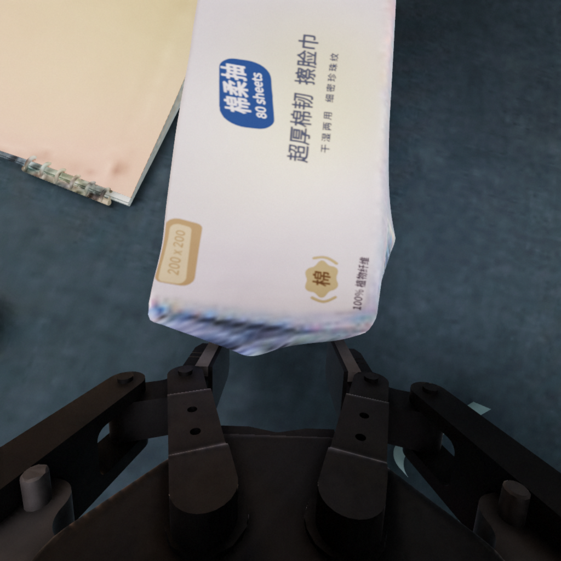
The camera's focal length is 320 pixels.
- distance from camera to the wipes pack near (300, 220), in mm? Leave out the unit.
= 133
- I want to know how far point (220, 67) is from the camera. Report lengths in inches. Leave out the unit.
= 5.6
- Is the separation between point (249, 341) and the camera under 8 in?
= yes
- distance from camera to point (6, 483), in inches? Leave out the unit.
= 2.5
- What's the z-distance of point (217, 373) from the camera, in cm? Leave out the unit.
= 12.9
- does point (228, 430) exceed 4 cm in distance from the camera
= yes
